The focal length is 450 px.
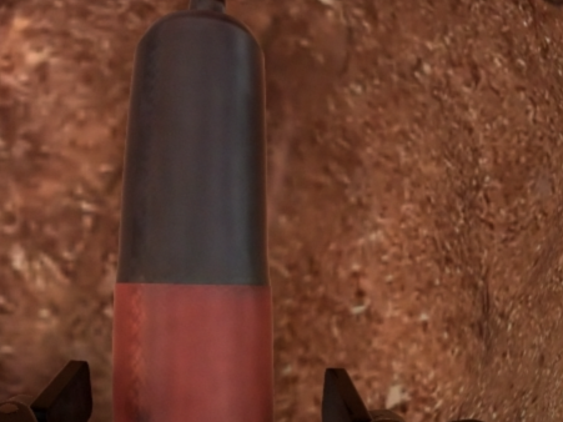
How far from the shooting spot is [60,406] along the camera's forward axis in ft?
0.356

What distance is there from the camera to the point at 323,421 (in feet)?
0.459

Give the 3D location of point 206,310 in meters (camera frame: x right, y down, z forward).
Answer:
(-0.021, 0.028, 0.123)

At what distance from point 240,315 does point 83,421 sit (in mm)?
66

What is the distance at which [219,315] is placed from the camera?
12.4 cm

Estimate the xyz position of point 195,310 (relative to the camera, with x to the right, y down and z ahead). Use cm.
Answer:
(-2.4, 2.8, 12.2)

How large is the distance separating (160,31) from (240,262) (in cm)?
8.3

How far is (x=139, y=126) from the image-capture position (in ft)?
0.447

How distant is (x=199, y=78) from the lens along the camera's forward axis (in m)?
0.137

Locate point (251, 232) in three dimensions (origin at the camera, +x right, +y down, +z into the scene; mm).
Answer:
(-9, 7, 137)

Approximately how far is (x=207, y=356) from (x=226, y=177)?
5.3 centimetres

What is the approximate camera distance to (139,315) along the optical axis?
0.399 feet

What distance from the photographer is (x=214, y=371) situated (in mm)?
120

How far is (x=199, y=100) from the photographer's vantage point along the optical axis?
136 millimetres

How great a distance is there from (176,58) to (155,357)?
0.094 meters

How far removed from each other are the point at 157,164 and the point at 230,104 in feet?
0.100

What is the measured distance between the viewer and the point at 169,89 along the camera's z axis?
0.443 ft

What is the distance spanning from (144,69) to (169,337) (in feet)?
0.288
